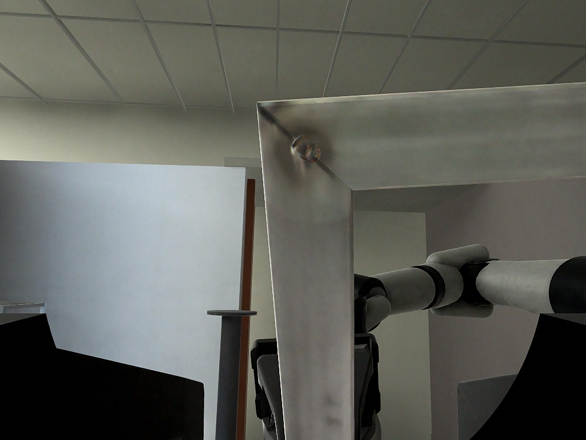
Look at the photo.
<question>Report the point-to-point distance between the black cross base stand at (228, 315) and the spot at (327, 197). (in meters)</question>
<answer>1.888</answer>
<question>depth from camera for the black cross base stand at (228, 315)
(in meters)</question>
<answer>1.972</answer>
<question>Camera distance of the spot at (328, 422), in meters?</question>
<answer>0.222</answer>
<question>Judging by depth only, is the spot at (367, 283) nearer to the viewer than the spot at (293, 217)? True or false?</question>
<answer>false</answer>
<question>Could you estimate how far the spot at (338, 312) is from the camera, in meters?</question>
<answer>0.196</answer>
